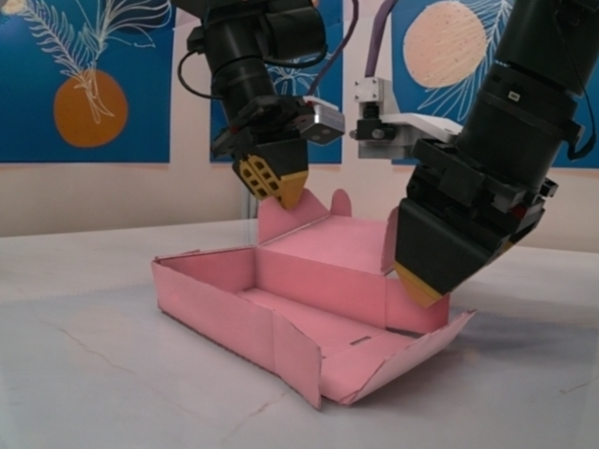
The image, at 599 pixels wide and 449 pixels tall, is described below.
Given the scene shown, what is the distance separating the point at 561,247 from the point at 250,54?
21.80 inches

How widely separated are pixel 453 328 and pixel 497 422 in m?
0.068

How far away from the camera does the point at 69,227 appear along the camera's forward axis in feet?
2.568

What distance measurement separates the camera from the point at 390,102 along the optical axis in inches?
10.39

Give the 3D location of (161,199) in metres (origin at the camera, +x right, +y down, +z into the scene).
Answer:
(-0.306, -0.054, 0.931)

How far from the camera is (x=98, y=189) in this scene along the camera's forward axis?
0.822 metres

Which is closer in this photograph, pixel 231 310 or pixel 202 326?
pixel 231 310

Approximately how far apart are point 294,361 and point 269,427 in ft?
0.124

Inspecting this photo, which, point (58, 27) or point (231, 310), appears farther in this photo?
point (58, 27)

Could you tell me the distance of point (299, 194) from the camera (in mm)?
421

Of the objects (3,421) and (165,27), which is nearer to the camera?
(3,421)

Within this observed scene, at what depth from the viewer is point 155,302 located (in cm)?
35.9

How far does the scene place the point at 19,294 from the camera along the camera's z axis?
34.6 centimetres

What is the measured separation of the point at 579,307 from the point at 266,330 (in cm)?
27.5

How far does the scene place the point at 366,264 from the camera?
31.8 centimetres

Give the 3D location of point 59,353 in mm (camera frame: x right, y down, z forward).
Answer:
(-151, 83, 237)

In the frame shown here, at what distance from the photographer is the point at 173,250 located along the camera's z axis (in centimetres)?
60.9
